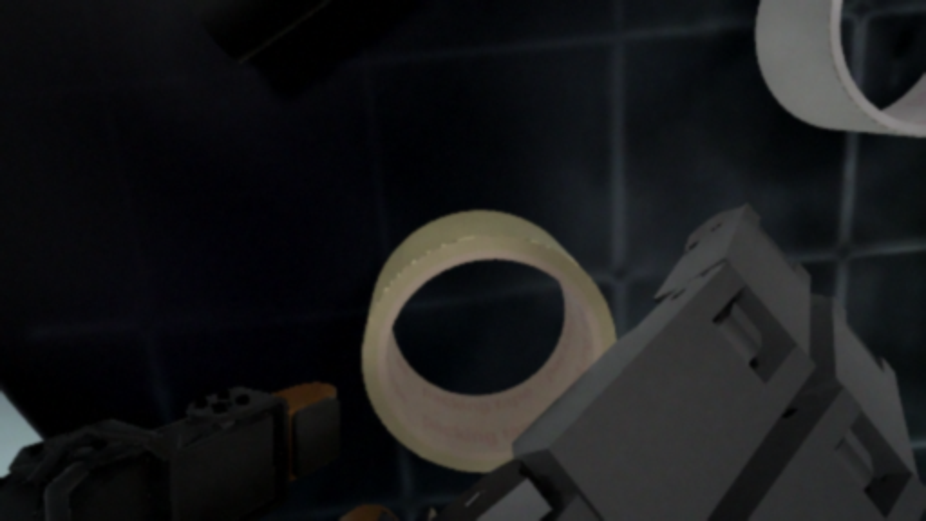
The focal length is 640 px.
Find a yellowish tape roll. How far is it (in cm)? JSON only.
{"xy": [449, 241], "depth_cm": 22.4}
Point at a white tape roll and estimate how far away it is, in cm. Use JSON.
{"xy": [829, 87], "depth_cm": 22.6}
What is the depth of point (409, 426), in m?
0.240
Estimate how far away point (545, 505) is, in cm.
8.7
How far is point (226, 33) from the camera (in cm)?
21.8
